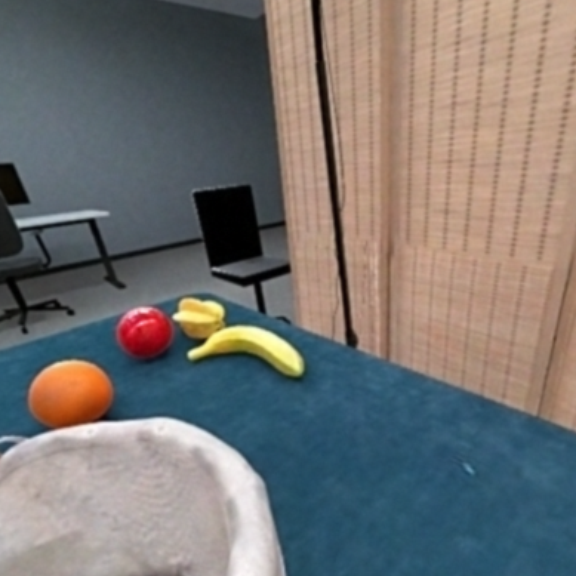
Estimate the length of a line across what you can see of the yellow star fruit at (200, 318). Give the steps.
Real span ≈ 8.0 cm
Endpoints: (173, 318), (220, 318)
Apparent span = 220 − 173 = 47 px
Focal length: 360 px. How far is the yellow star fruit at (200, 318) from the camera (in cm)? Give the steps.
Distance from the camera = focal length × real span ÷ apparent span = 360 × 8.0 ÷ 47 = 61.3 cm
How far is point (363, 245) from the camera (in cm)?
115.5
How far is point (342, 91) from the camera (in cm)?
103.0
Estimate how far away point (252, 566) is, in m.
0.126
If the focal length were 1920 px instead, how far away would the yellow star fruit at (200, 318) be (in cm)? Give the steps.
Distance from the camera = focal length × real span ÷ apparent span = 1920 × 8.0 ÷ 47 = 326.8 cm
